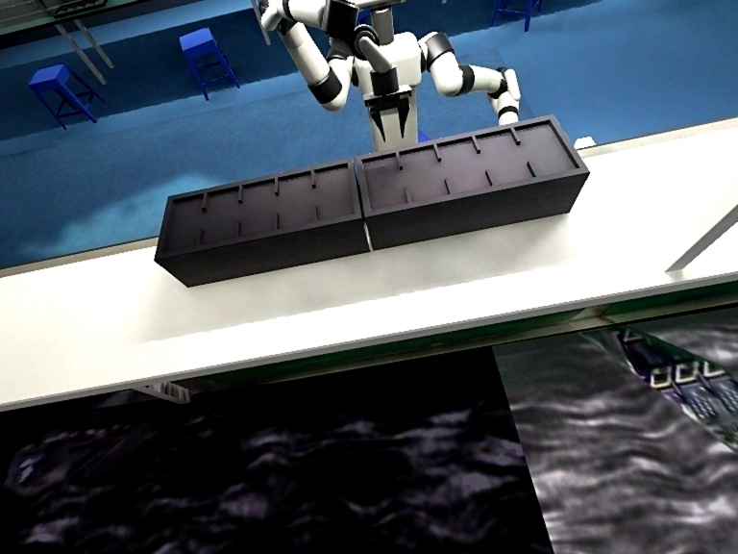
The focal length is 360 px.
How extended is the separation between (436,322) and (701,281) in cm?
57.1

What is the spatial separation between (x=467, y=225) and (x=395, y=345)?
0.464 metres

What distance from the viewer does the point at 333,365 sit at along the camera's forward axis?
1.231m

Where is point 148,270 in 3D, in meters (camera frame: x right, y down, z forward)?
(-0.610, -0.017, 0.987)

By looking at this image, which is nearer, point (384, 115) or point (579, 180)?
point (579, 180)

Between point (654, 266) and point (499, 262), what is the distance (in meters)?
0.320

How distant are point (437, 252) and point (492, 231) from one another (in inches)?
5.76

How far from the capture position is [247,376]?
123.5 centimetres

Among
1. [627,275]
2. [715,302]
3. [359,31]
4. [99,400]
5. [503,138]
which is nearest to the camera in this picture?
[359,31]

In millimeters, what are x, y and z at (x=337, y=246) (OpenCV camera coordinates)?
(-76, -74, 867)

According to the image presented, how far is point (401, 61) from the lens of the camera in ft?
3.465

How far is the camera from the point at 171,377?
2.778ft

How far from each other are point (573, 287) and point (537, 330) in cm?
45.2

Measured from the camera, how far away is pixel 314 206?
0.829m

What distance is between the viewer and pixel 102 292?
0.973 m

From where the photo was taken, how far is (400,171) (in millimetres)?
859

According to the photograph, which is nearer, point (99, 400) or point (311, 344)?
point (311, 344)

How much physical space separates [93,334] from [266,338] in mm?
470

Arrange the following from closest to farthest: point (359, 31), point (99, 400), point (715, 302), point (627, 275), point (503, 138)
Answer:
point (359, 31) → point (627, 275) → point (503, 138) → point (715, 302) → point (99, 400)

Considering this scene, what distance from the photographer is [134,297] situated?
3.109 feet

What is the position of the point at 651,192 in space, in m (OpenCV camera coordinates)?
(0.685, -0.204, 0.867)

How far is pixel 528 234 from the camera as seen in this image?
2.826 feet
